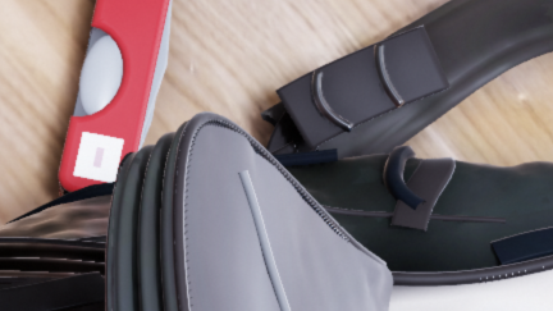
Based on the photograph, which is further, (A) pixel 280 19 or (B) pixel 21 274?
(A) pixel 280 19

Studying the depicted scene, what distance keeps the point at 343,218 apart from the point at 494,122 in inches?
5.54

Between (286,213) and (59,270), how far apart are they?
0.11 m

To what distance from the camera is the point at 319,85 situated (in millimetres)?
1206

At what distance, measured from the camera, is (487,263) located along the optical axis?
112.6cm

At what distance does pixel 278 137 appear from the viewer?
1.22m

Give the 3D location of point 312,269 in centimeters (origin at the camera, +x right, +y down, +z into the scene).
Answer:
(1.3, 3.9, 99.8)

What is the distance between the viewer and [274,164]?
0.99 metres

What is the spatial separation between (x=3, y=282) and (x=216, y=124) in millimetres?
129

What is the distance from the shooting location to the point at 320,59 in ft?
4.14

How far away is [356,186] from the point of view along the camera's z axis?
1.16 metres

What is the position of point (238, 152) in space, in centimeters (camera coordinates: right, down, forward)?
(-1.3, -0.1, 96.1)

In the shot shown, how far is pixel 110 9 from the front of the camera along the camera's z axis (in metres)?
1.24

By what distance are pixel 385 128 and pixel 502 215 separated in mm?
105

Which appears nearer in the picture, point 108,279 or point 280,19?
point 108,279

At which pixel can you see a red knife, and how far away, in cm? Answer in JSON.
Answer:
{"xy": [124, 117], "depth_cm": 122.3}

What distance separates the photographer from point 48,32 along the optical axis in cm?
125.7

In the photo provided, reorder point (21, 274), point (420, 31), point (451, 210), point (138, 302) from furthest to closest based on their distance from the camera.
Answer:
point (420, 31) > point (451, 210) > point (21, 274) > point (138, 302)
